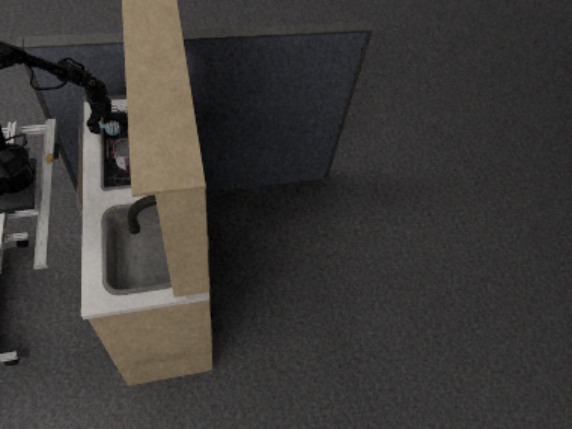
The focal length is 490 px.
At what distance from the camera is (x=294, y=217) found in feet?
6.657

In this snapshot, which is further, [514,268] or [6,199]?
[514,268]

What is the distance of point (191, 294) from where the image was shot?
3.656 ft

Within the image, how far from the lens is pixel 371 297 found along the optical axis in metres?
1.873

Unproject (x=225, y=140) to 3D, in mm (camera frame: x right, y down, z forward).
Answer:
(-227, -276, 1794)

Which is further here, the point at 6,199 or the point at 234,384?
the point at 234,384

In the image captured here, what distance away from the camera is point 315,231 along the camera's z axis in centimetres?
200.5

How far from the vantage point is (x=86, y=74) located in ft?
3.810

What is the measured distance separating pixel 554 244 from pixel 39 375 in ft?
6.748

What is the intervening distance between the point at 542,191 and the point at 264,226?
1.317 meters

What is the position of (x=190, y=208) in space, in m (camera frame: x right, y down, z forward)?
(-0.162, -0.011, 0.822)

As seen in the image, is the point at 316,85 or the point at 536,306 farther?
the point at 536,306

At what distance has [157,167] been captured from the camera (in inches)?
30.23

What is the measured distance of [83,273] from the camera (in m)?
1.115

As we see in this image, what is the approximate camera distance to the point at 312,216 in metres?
2.044

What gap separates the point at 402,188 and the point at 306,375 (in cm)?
94.3

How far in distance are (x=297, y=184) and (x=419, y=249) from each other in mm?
580

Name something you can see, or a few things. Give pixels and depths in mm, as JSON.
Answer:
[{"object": "tap spout", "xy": [134, 222], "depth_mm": 1065}]
